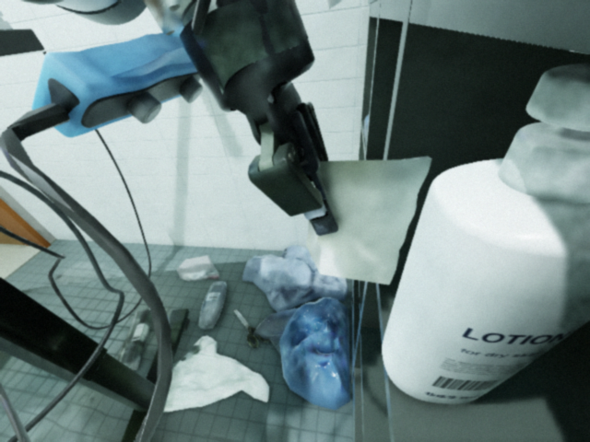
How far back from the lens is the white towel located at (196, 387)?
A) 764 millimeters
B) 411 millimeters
A
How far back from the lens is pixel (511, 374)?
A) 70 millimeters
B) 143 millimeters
B
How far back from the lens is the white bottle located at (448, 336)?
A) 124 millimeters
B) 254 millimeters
A
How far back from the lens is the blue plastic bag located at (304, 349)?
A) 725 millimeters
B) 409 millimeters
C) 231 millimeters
A
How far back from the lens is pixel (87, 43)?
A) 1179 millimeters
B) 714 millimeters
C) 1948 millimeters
B
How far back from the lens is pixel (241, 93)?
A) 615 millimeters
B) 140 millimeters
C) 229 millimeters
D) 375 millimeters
B
